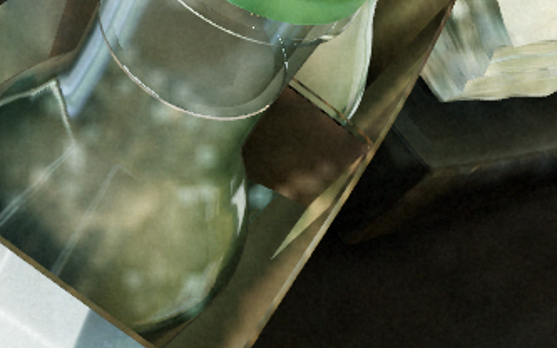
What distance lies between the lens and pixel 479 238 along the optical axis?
301 mm

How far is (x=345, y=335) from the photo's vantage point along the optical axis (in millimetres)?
242

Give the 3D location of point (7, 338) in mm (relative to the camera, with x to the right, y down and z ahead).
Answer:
(-36, 22, 89)

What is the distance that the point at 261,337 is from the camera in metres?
0.225

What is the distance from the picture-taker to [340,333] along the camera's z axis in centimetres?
24.1

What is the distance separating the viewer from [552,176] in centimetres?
32.7

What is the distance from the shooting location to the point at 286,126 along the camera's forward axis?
0.122m

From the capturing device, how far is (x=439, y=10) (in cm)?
16.1

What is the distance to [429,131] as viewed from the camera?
0.253 meters

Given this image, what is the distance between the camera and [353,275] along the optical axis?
0.847ft
